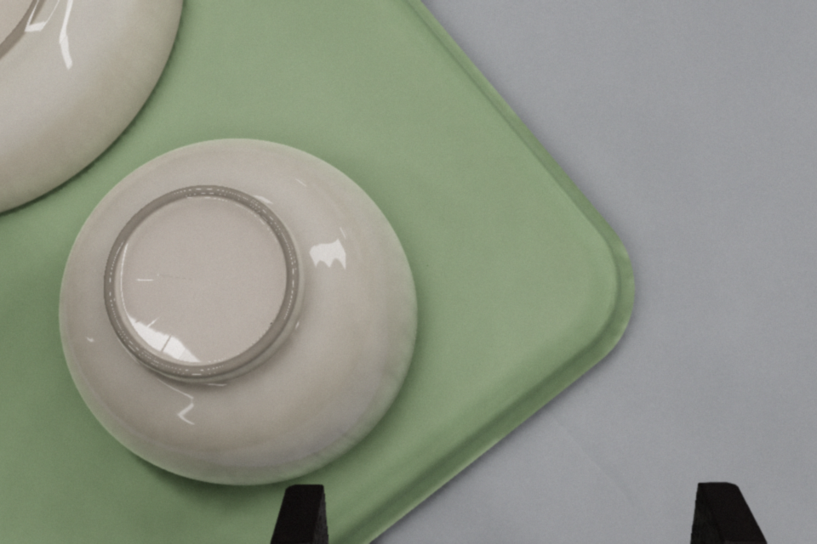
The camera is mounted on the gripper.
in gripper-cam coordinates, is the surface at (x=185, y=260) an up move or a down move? up
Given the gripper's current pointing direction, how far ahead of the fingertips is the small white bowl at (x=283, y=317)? 7.8 cm
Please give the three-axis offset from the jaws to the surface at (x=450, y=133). 1.0 cm left; 2.7 cm up; 17.5 cm forward
